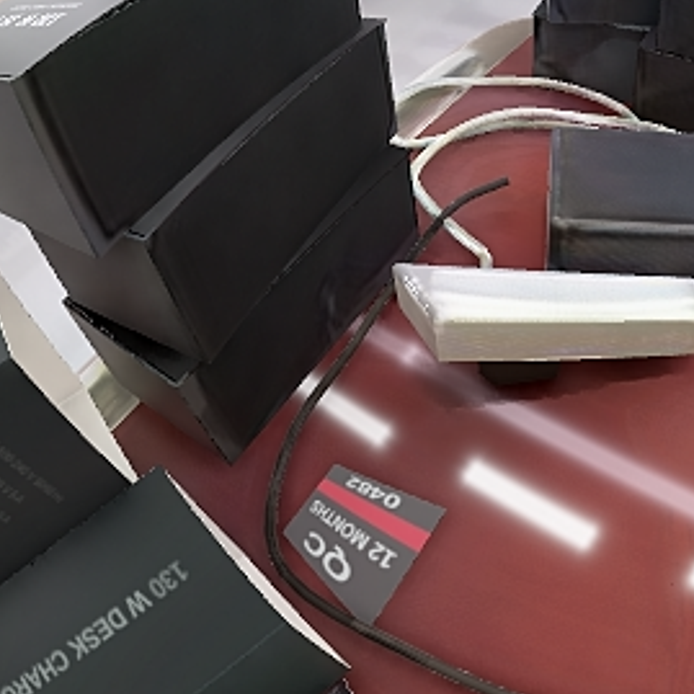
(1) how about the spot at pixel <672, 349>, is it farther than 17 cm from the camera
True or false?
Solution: True.
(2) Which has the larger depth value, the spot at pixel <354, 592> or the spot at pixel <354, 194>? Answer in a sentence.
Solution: In terms of distance to the camera, between the spot at pixel <354, 592> and the spot at pixel <354, 194> the larger belongs to the spot at pixel <354, 194>.
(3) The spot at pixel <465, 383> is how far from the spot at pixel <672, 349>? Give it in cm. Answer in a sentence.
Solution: The straight-line distance between the spot at pixel <672, 349> and the spot at pixel <465, 383> is 10.7 cm.
